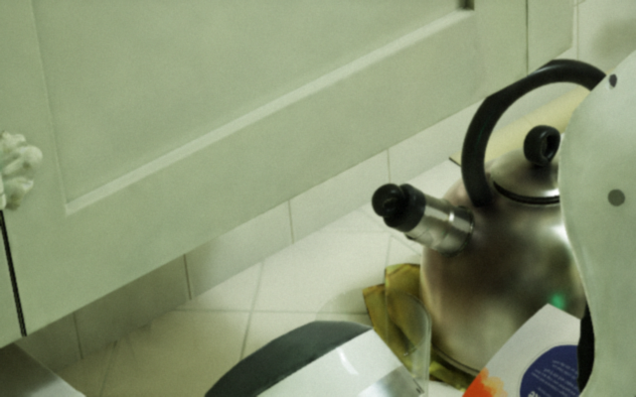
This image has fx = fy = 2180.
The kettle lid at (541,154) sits 1.68m from the camera.
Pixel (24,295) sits 1.27m from the camera.
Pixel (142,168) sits 1.29m from the camera.
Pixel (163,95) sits 1.28m from the camera.
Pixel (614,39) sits 2.04m from the camera.
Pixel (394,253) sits 1.87m from the camera.
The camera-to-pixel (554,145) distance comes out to 1.70m.
